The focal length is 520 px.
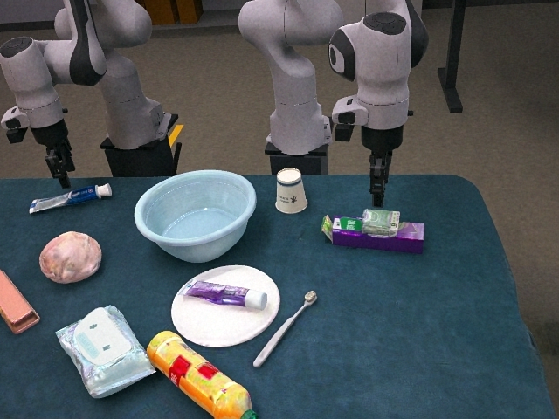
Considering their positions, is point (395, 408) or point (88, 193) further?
point (88, 193)

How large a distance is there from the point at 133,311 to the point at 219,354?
21.3cm

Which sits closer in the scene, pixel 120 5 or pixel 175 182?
pixel 175 182

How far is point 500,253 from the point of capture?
1.054 metres

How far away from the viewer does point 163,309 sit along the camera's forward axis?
1012mm

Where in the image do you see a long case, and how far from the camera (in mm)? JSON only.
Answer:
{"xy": [16, 312], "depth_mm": 1005}

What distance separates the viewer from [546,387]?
814 mm

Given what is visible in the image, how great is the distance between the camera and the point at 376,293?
0.997m

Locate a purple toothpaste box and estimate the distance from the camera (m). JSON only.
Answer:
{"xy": [410, 240], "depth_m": 1.058}

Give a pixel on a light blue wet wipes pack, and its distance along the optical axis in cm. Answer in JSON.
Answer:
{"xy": [107, 370], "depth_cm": 83.6}

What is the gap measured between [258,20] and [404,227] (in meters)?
0.593

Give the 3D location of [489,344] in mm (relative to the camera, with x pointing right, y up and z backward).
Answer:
(355, -228, -884)

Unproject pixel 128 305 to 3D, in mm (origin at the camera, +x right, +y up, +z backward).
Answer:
(-297, -188, -1029)

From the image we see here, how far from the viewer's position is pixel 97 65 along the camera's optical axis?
1158mm

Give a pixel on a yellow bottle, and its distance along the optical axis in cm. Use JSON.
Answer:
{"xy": [188, 370], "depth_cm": 82.4}

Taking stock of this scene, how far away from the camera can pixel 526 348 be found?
0.871m

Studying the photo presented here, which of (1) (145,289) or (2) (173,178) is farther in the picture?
(2) (173,178)

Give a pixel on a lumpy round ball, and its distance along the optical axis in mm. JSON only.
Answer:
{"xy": [79, 259], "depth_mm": 1066}

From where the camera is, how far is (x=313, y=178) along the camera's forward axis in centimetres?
132.6

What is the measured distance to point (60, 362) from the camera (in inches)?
36.67

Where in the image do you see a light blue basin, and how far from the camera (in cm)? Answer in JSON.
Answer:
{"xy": [221, 209], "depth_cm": 123.9}

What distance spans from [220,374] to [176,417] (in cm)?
10.0

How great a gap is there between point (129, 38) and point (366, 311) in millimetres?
902
